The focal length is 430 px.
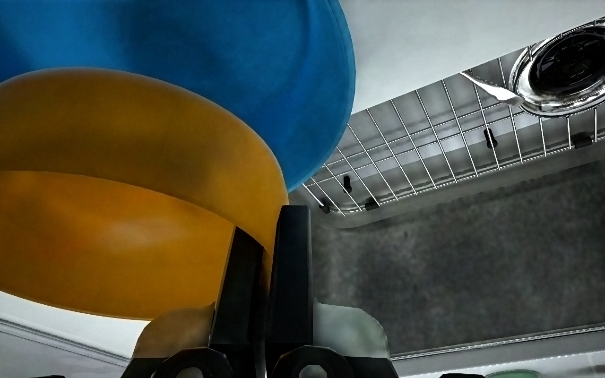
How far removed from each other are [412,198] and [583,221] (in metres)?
0.204

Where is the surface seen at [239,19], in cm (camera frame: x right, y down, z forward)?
(-1.9, -5.2, 13.4)

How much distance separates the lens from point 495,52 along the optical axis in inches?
5.86

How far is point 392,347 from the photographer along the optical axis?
52.9cm

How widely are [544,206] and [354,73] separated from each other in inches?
19.89

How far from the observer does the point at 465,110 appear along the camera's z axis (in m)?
0.503

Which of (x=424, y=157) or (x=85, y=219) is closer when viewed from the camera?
(x=85, y=219)

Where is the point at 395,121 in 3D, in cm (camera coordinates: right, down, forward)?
(11.2, -8.1, 51.9)

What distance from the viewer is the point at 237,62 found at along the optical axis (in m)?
0.147

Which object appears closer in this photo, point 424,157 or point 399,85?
point 399,85

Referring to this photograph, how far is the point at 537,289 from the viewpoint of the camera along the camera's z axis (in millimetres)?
483

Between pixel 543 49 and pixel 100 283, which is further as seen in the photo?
pixel 543 49

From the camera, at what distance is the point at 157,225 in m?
0.128

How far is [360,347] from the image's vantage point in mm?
68

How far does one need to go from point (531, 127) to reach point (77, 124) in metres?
0.559

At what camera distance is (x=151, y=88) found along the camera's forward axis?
0.077m

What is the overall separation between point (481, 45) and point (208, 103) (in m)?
0.106
